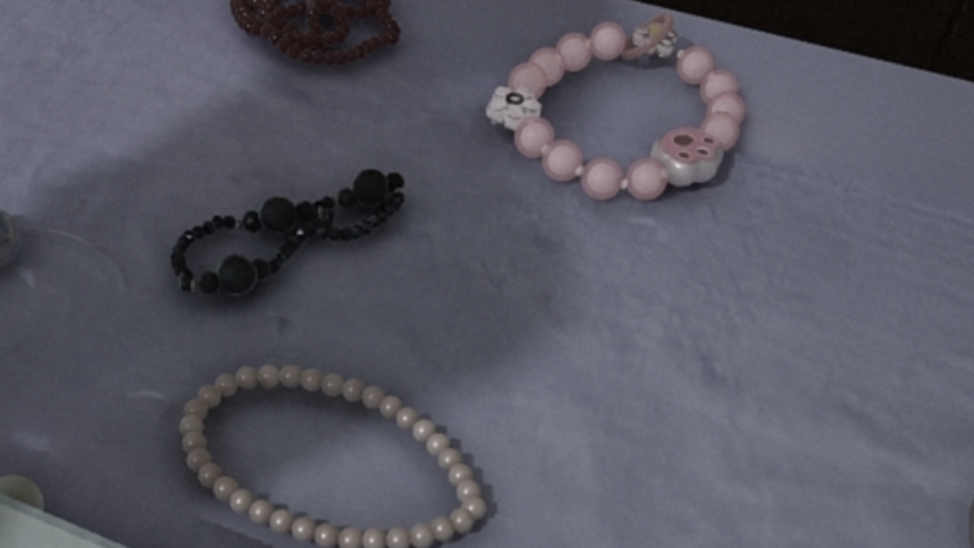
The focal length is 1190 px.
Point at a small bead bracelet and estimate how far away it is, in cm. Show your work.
Location: (316, 379)
Endpoints: (182, 418), (485, 505)
Span in pixels = √((485 − 182)² + (505 − 418)²) = 315 px
Real span ≈ 7.5 cm
Depth = focal length × real span ÷ span in pixels = 1190 × 7.5 ÷ 315 = 28.3 cm
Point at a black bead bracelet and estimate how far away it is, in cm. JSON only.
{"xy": [228, 276], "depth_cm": 31.5}
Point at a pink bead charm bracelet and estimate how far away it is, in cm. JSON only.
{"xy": [674, 165], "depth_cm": 35.6}
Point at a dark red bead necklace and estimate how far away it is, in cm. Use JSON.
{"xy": [286, 32], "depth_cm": 40.6}
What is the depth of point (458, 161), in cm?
36.9
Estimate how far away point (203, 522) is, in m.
0.273
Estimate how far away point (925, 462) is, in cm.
29.8
